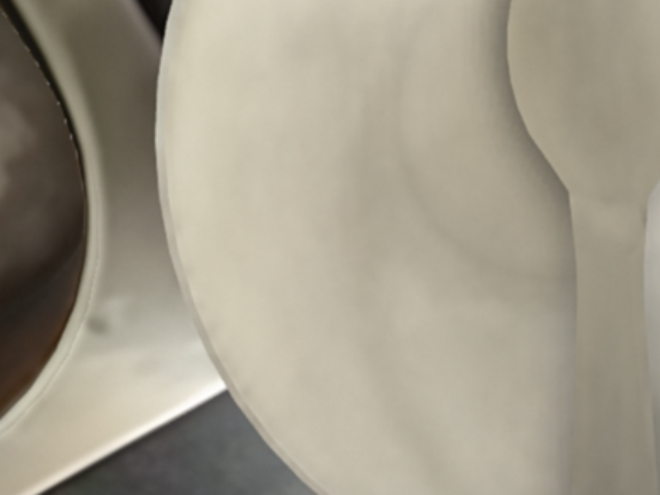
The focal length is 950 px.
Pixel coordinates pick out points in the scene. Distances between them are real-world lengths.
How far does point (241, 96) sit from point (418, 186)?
0.153ft

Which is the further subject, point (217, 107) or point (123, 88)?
point (123, 88)

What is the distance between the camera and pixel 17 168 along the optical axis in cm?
37.6

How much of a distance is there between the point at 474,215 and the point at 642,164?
35mm

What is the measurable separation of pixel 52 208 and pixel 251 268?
23.3 centimetres

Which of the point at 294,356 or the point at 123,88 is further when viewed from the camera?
the point at 123,88

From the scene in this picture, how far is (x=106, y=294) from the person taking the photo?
9.66 inches

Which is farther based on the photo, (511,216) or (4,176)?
(4,176)

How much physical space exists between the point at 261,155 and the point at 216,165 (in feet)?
0.050

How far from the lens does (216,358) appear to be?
0.148 m

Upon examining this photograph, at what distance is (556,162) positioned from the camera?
0.564 ft

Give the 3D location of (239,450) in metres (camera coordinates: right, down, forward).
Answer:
(-0.025, 0.055, 0.261)

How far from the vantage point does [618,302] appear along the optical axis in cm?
16.6

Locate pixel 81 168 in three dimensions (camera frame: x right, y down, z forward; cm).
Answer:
(-6.4, -2.0, 23.7)

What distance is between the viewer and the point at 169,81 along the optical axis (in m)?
0.136

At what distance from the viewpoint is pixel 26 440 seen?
254 mm

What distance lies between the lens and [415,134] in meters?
0.190
